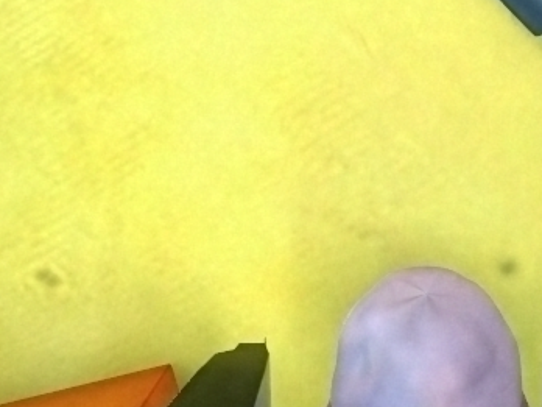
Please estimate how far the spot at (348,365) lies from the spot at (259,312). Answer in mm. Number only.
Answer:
38
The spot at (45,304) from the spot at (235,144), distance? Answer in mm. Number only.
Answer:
56
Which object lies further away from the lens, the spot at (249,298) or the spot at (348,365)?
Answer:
spot at (249,298)
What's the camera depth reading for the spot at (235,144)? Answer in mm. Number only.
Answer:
164
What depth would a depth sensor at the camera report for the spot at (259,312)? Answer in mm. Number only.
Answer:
173
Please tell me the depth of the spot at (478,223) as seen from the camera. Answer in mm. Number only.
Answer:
159
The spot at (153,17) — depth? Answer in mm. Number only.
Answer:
160
